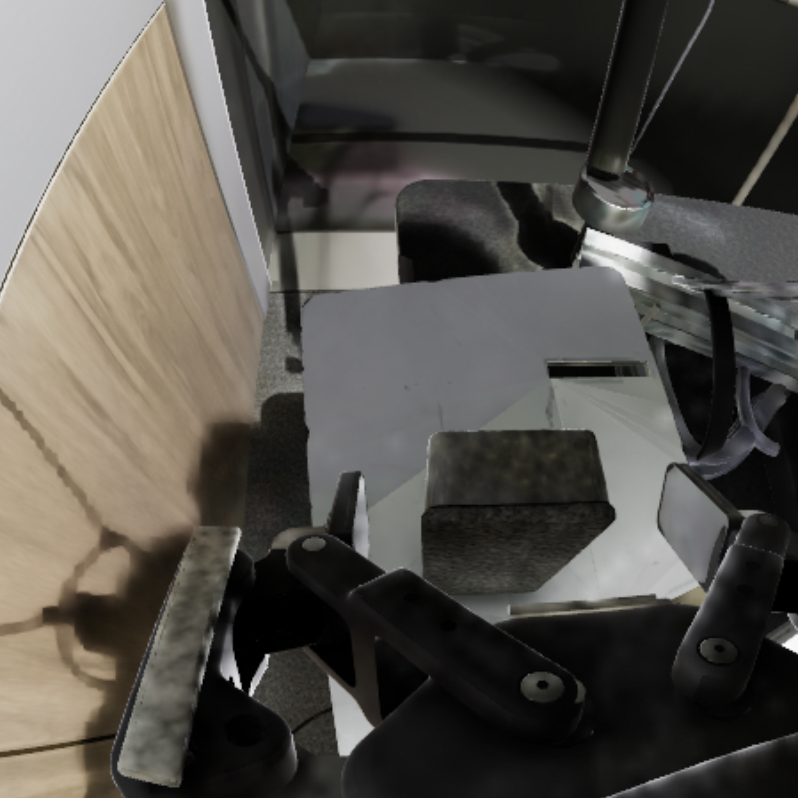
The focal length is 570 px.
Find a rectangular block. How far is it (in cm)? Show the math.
Position in the image: (541, 507)
Opposite edges: (423, 513), (614, 510)
Size in pixels = sqrt((614 - 423)^2 + (513 - 510)^2) = 191 px
Actual size ≈ 5.2 cm
Depth = focal length * actual size / size in pixels = 570 * 5.2 / 191 = 15.5 cm
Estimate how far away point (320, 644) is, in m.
0.110
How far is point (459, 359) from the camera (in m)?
0.309
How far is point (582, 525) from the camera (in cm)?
14.9
